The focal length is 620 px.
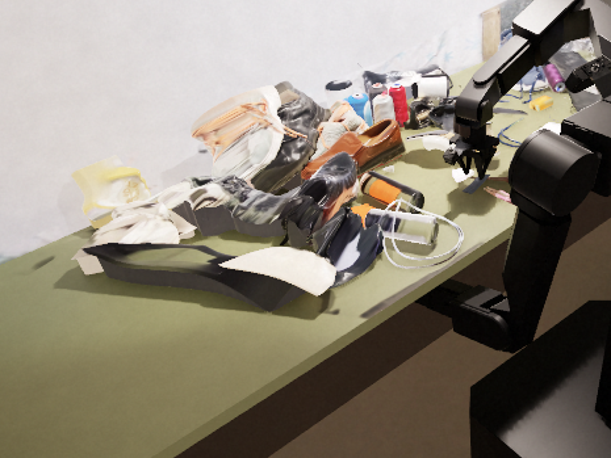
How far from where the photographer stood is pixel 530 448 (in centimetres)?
137.6

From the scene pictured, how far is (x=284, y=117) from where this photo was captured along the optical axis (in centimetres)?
164.0

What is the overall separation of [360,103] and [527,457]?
3.409 feet

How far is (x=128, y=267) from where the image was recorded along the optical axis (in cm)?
140.0

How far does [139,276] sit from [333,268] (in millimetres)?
434

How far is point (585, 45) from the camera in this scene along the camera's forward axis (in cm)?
195.1

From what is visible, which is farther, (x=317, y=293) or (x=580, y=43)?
(x=580, y=43)

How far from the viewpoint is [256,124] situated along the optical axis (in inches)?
62.06

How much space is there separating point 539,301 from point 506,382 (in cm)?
46.4

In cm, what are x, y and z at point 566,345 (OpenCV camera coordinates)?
(71.0, 31.7, 160.3)

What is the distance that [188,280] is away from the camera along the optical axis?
135.8 cm

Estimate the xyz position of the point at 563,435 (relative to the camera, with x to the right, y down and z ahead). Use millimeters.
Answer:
(610, 490, 1385)

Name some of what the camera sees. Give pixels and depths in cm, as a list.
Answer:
- black shoe (317,205): 138.6 cm
- black curved strip (201,259): 136.9 cm
- mottled grey shoe (237,198): 149.0 cm

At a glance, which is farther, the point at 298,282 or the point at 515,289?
the point at 298,282

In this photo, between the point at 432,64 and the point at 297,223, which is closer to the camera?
the point at 297,223

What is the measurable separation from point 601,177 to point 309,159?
762mm

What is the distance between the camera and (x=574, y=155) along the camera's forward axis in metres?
0.975

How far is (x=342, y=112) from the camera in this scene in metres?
1.694
